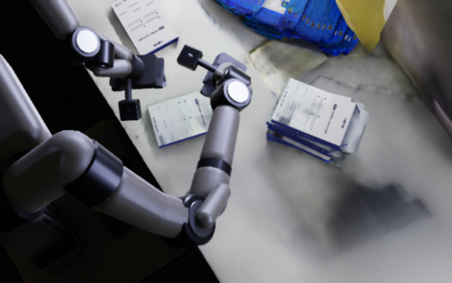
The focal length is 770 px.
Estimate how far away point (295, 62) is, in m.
1.791
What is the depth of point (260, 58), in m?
1.795
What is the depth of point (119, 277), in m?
2.223
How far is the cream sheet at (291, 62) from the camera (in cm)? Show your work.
Physical span ≈ 10.4 cm
Edge pixels: (278, 39), (299, 77)
Apparent span = √((299 - 278)² + (77 - 39)²) = 43 px
Distance = focal length × physical span / apparent span = 770 × 10.4 / 43 = 186.2 cm
